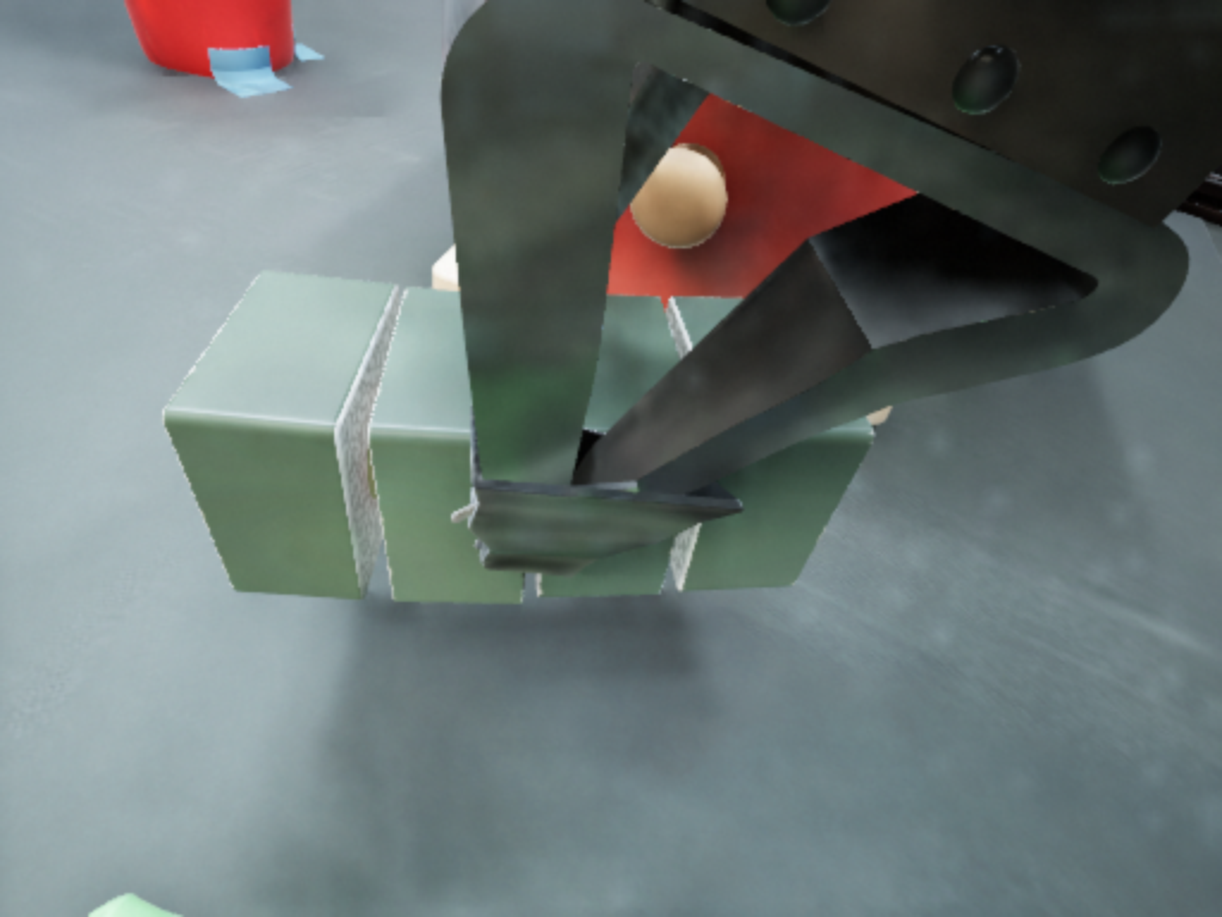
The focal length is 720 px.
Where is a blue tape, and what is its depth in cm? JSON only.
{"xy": [235, 77], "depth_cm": 34.1}
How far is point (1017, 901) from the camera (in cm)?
12.6
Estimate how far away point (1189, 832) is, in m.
0.14
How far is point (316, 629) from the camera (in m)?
0.14
